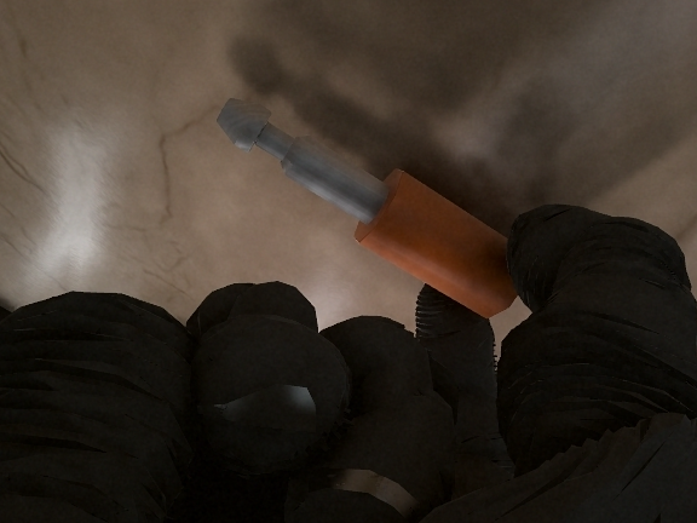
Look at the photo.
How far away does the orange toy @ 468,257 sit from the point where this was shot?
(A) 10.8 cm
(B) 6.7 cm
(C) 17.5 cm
(A)
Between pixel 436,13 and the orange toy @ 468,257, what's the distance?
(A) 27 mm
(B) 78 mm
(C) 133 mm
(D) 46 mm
(D)
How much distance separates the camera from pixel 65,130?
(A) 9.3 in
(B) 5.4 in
(B)
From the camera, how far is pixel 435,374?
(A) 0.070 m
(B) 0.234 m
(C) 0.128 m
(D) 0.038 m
(A)
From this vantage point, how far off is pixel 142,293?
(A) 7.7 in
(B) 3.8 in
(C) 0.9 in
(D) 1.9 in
(A)
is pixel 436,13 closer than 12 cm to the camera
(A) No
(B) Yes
(B)
